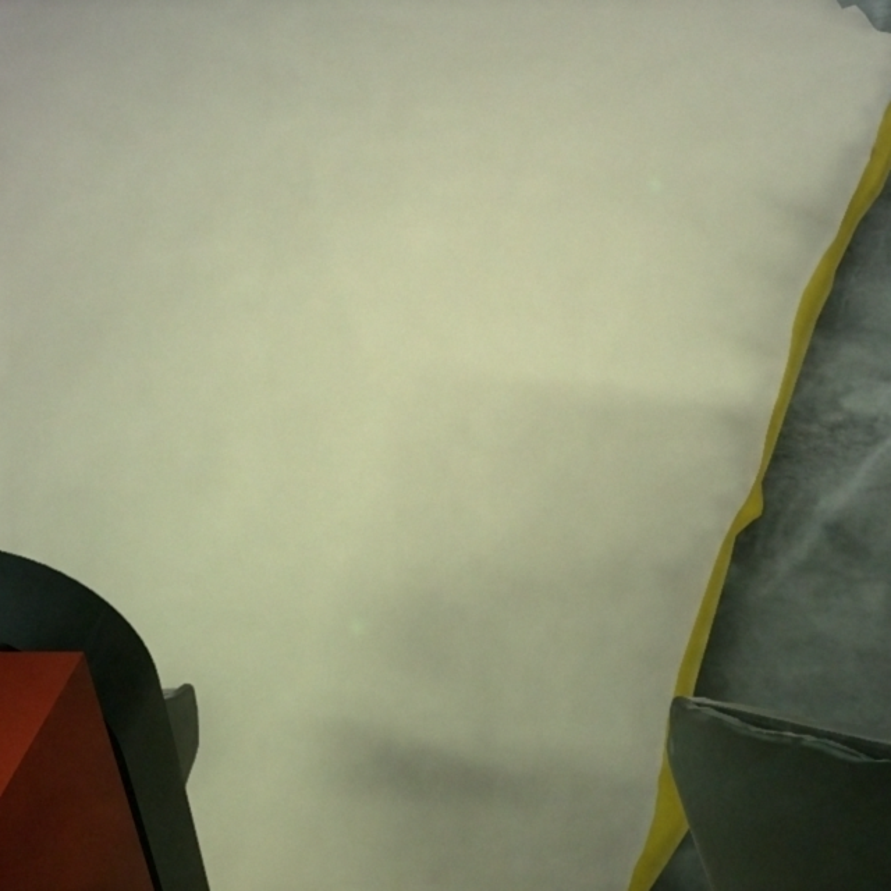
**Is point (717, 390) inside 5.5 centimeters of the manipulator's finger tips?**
Nope.

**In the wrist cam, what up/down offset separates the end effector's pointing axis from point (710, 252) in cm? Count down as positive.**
-4.0

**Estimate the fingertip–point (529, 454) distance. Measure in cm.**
9.0

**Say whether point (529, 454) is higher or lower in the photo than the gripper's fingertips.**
Higher.

